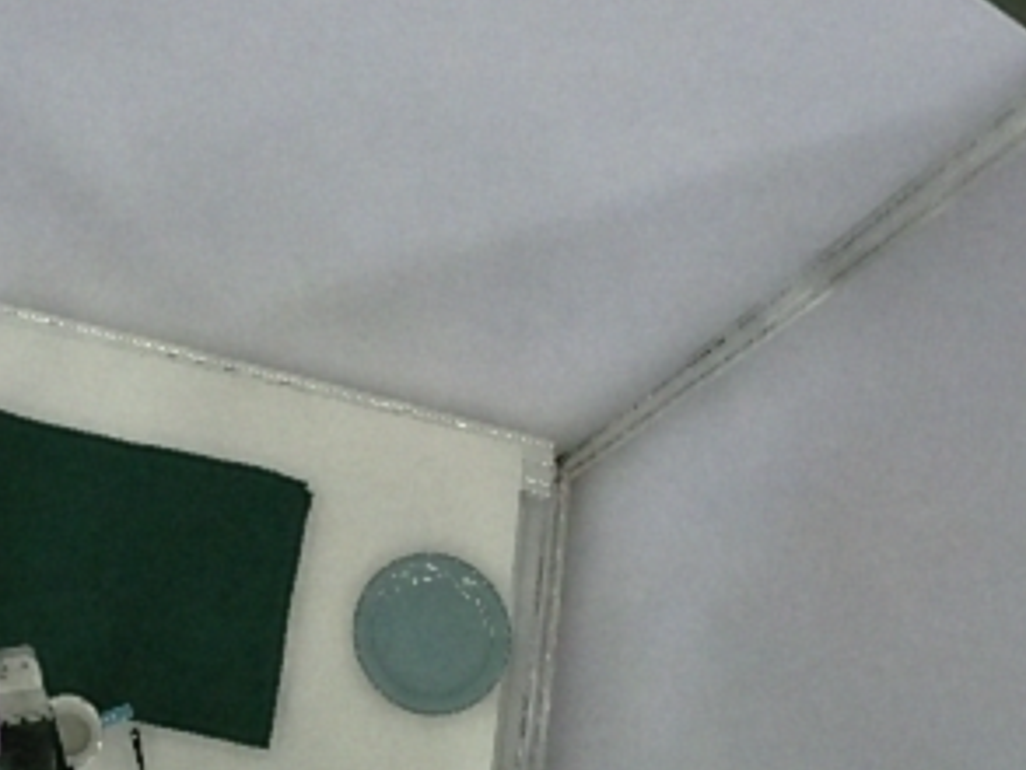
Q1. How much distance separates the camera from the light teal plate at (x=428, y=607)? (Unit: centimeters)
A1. 124.2

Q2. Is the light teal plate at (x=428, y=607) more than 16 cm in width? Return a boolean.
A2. True

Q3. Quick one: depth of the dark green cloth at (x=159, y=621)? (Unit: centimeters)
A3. 113.6

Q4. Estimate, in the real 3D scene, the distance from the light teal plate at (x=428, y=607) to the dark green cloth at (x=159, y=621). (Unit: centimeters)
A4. 35.9

